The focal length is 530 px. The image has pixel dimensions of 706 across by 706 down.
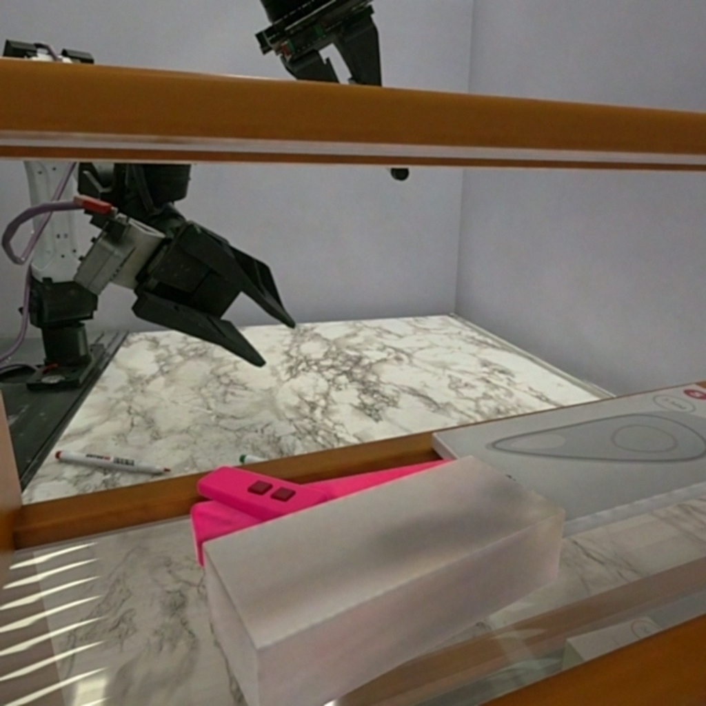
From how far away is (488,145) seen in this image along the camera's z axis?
0.115 m

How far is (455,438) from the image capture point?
0.774 feet

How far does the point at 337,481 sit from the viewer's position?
0.206 meters

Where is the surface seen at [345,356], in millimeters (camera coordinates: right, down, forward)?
(-14, 7, 931)

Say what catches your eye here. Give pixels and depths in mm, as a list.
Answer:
- brown wooden shelf rack (32, 111): 83 mm
- white pen (115, 461): 547 mm

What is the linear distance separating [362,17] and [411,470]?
0.276 m

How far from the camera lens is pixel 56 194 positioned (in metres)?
0.508

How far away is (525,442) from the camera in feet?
0.771

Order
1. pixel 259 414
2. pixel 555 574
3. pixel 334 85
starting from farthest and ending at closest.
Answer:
pixel 259 414 → pixel 555 574 → pixel 334 85

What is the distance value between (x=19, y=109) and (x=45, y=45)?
71.5 centimetres

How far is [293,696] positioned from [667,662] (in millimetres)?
97

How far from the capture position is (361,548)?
14.4 cm

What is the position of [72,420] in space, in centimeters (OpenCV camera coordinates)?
(-35.6, 8.6, 66.9)

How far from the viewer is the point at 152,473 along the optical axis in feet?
1.776

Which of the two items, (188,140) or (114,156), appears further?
(114,156)

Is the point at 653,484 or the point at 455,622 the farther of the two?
the point at 653,484

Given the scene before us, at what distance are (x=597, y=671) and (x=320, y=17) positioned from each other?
355 mm

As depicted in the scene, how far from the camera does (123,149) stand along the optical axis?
0.164 meters
